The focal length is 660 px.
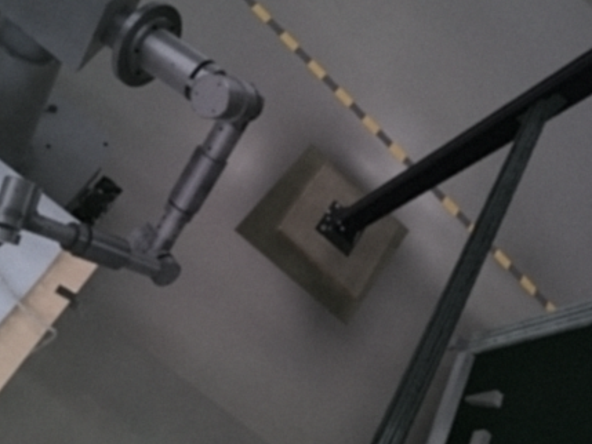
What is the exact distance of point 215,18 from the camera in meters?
2.763

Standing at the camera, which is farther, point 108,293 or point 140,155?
point 140,155

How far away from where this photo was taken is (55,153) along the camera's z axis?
6.128 ft

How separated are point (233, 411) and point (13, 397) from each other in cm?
70.3

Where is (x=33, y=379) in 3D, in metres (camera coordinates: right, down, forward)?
(-0.770, 0.465, 1.903)

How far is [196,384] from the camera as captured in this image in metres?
2.159

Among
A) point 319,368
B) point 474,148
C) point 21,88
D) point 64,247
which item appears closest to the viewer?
point 64,247

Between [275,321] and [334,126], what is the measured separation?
0.952 m

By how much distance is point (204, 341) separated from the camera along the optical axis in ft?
7.304

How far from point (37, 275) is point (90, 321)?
0.713 metres

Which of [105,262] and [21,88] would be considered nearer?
[105,262]

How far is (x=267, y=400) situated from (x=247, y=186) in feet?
2.615

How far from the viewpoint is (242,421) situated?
2.196 meters

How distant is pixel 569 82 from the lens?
5.829ft

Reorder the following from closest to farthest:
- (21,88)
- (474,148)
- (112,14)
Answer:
(112,14), (21,88), (474,148)

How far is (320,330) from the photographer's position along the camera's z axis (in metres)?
2.481

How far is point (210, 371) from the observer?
219.9 cm

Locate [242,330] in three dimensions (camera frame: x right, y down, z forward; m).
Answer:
(-0.189, 0.378, 2.313)

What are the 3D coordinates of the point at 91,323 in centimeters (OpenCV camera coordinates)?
(-64.3, 32.0, 204.9)

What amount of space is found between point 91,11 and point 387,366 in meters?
1.873

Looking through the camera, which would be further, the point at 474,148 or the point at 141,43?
the point at 474,148

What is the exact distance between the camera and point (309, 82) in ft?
9.544

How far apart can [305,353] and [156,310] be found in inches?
22.76
